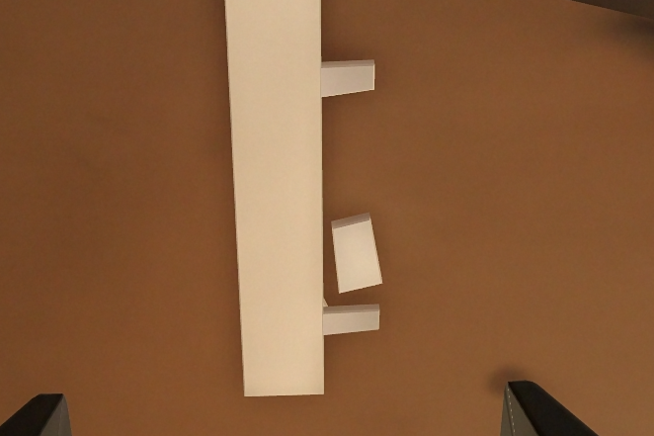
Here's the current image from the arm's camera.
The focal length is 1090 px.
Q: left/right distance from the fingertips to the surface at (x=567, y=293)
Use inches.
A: The left/right gap between the gripper fingers and the surface at (x=567, y=293) measures 2 inches to the right.
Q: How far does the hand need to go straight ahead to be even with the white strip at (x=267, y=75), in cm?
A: The approach-axis offset between the TCP and the white strip at (x=267, y=75) is 5 centimeters.
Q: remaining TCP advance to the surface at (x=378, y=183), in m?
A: Depth-wise, along the approach, the surface at (x=378, y=183) lies in front of the fingers by 0.05 meters.
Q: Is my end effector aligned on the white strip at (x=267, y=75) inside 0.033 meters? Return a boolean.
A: true
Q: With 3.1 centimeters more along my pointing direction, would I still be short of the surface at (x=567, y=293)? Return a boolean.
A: true
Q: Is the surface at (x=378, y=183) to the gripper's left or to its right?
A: Horizontally, the surface at (x=378, y=183) is offset from the gripper to the right.
